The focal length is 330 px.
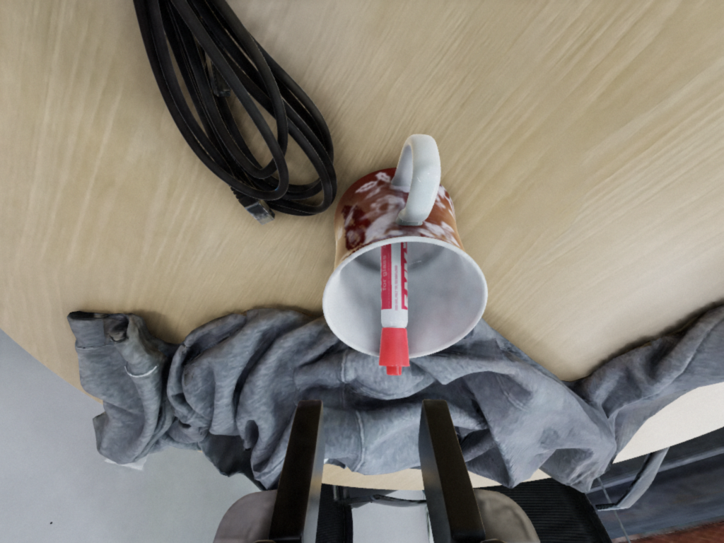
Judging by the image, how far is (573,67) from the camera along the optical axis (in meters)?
0.194

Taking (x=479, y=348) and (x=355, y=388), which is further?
(x=355, y=388)

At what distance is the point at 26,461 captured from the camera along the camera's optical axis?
3.260 ft

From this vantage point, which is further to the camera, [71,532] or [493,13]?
[71,532]

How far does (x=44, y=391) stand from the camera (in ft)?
3.665

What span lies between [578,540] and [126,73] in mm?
1399

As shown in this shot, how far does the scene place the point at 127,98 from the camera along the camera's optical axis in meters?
0.206

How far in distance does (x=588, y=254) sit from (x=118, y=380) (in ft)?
1.567

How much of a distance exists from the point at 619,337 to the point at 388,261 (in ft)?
0.947

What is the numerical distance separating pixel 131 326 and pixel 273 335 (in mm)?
124

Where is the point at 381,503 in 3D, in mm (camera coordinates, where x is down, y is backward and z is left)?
(659, -947, -55)

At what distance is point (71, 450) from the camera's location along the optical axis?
106.8cm

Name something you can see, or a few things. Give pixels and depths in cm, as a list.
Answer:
- black coiled cable [209, 38]: 14.5 cm

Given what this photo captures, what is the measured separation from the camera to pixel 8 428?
3.325ft

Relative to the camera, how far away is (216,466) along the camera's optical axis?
0.362 meters

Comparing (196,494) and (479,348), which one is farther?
(196,494)

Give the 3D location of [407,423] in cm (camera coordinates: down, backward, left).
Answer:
(13.4, -29.3, -4.0)

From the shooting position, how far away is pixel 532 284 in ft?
0.977
